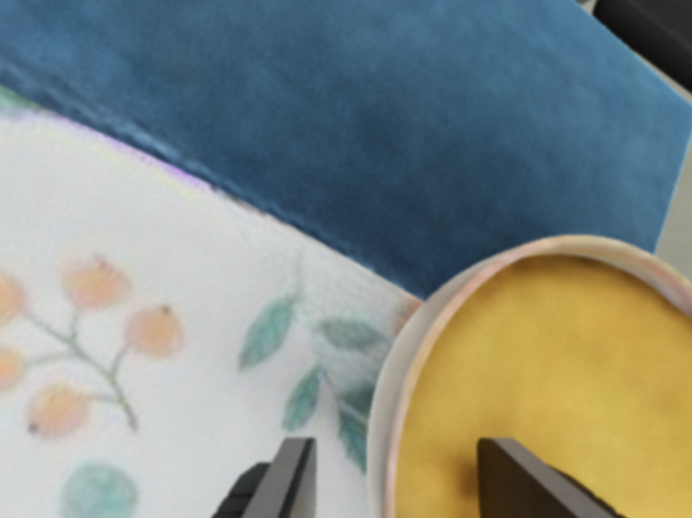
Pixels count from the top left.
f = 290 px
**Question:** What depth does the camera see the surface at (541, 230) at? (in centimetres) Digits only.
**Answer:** 14.1

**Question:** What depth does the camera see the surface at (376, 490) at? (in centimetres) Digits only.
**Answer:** 5.8

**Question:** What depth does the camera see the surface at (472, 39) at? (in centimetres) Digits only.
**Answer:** 15.1

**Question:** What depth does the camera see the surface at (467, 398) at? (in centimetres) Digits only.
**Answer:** 7.2

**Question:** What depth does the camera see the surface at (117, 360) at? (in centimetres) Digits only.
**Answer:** 9.7

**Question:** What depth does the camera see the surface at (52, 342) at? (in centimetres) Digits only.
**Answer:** 9.4

